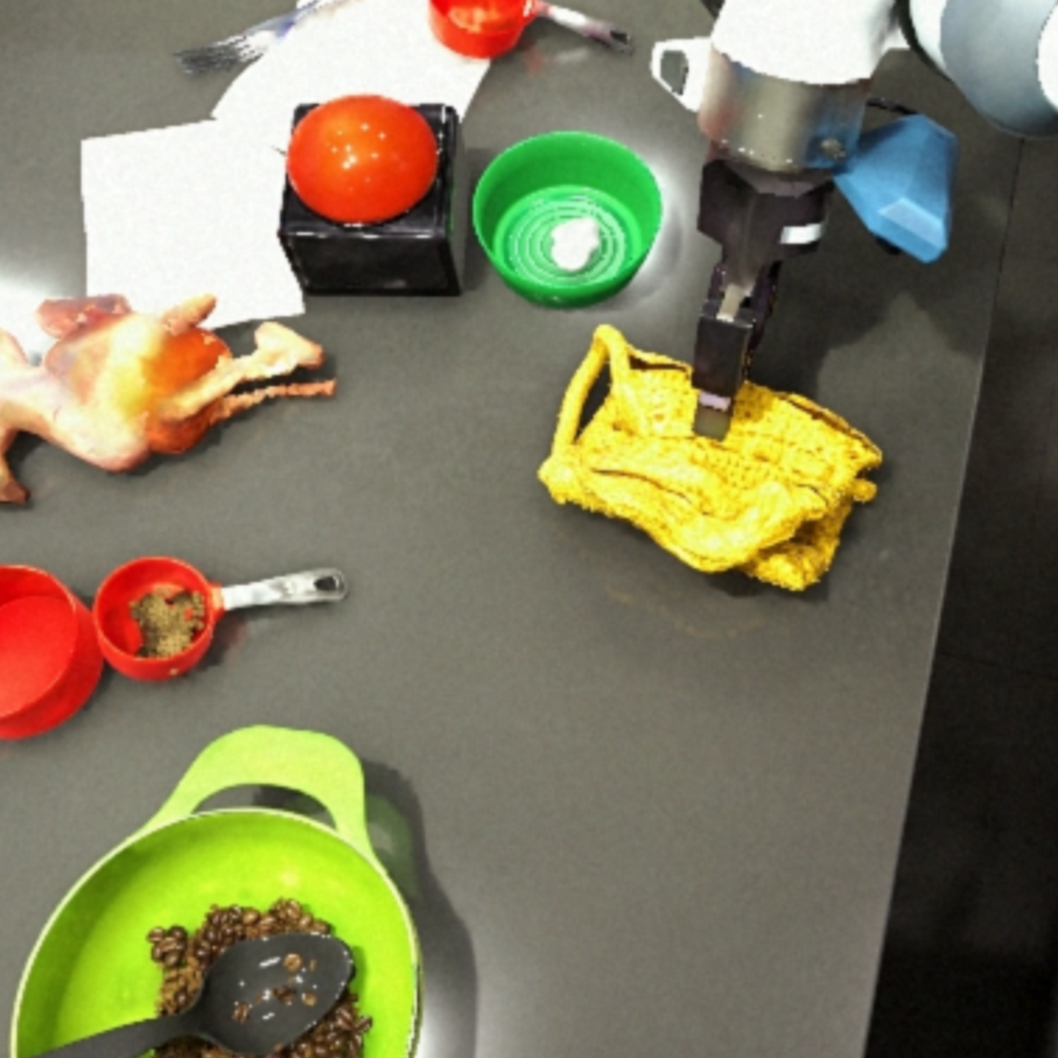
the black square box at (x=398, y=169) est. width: 115 millimeters.
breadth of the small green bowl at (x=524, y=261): 121 millimeters.
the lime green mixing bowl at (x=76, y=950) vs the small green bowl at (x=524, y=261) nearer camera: The lime green mixing bowl.
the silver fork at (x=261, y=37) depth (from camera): 1024 millimeters.
